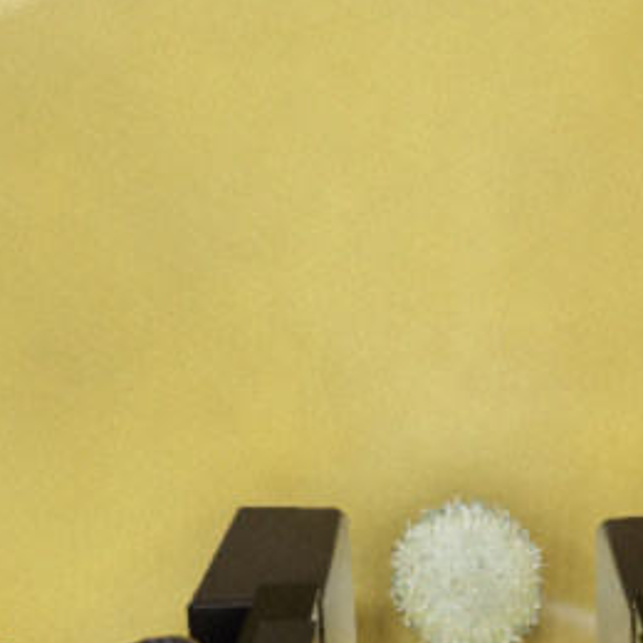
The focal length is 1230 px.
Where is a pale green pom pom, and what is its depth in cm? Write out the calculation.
Pixel: (466, 579)
Opposite edges: (420, 517), (519, 640)
Apparent size = √((519 - 420)² + (640 - 517)²) = 158 px
Physical size ≈ 1.4 cm
Distance = focal length × physical size / apparent size = 1230 × 1.4 / 158 = 10.9 cm
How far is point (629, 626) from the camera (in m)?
0.08
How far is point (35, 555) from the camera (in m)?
0.10
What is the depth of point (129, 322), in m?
0.09
